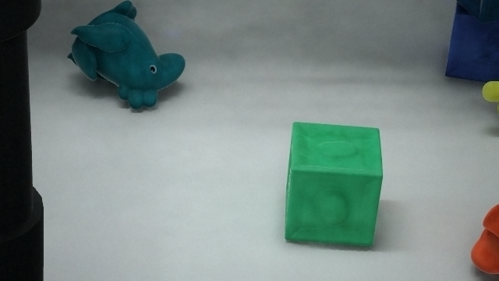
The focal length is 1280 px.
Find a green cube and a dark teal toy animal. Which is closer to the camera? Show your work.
Green cube: at (327, 186), depth ≈ 76.8 cm
Dark teal toy animal: at (126, 44), depth ≈ 89.5 cm
Compare the depths: 76.8 < 89.5
Closer to the camera: green cube
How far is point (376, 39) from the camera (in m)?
1.017
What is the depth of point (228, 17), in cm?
103.2
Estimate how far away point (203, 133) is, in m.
0.885
